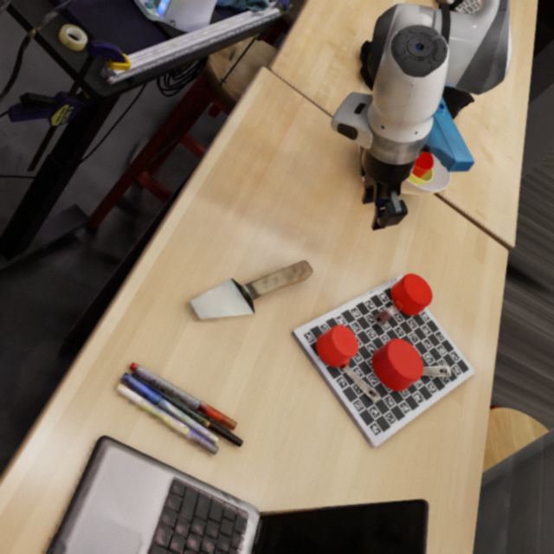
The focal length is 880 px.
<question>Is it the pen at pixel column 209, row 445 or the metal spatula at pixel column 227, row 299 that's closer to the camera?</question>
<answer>The pen</answer>
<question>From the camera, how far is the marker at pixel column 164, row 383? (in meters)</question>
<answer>1.07 m</answer>
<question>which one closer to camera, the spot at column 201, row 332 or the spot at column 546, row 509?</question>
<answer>The spot at column 201, row 332</answer>
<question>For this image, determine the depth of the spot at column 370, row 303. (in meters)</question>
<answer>1.38 m</answer>
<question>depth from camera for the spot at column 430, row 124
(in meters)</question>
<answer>1.15 m</answer>
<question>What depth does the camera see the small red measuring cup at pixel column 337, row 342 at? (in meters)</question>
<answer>1.22 m</answer>
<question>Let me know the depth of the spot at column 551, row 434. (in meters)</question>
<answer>1.49 m</answer>
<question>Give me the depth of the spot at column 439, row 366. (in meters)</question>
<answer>1.37 m</answer>
